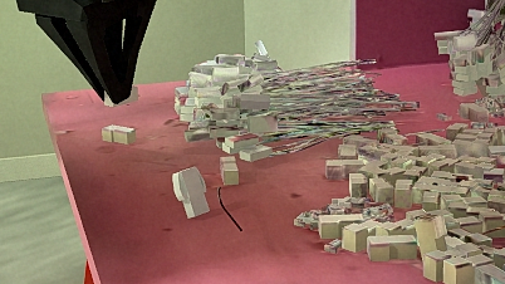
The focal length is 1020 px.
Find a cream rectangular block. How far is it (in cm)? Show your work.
Location: (386, 248)
Opposite edges: (367, 248), (417, 248)
Apparent span = 417 - 367 = 50 px
Real span ≈ 2.6 cm
Depth = focal length * real span / apparent span = 1020 * 2.6 / 50 = 53.0 cm
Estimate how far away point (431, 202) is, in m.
0.581
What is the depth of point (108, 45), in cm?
71.0
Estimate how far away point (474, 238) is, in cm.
52.7
